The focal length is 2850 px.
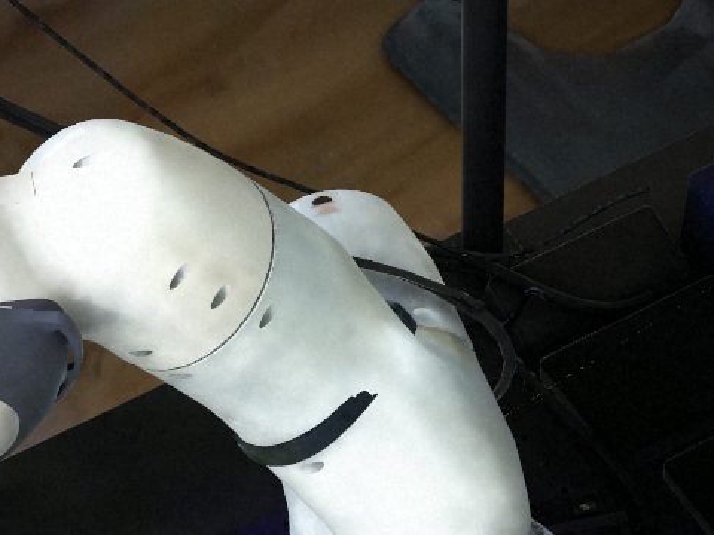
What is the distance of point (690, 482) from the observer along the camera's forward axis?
193.6cm

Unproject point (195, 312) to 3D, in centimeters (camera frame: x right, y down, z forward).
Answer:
(-7.7, 2.2, 136.9)

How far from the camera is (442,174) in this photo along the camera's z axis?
10.380 feet

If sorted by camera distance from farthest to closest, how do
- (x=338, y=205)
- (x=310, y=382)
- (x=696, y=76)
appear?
(x=696, y=76) → (x=338, y=205) → (x=310, y=382)

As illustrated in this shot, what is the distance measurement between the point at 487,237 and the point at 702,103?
1.223 metres

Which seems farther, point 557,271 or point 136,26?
point 136,26

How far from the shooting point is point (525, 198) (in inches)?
123.76

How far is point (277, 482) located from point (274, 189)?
3.910ft

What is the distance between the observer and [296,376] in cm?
143.7

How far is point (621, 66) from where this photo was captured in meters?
3.239

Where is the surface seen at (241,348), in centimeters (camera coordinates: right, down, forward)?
(-5.7, 4.0, 140.3)

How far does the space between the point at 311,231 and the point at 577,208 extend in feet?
2.313

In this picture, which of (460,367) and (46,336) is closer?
(46,336)

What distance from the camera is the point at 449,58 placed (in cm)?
324.7

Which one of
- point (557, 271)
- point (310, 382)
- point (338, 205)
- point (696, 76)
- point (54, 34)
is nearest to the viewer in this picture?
point (310, 382)

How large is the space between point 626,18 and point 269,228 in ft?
6.394

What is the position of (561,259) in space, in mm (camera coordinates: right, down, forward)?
(147, -6, 2046)

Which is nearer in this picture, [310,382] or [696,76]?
[310,382]

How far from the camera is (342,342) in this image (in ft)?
4.750

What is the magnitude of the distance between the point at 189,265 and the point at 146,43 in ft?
6.391

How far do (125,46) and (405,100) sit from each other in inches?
12.98

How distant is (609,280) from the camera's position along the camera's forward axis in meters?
2.043

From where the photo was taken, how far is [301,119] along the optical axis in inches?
126.42
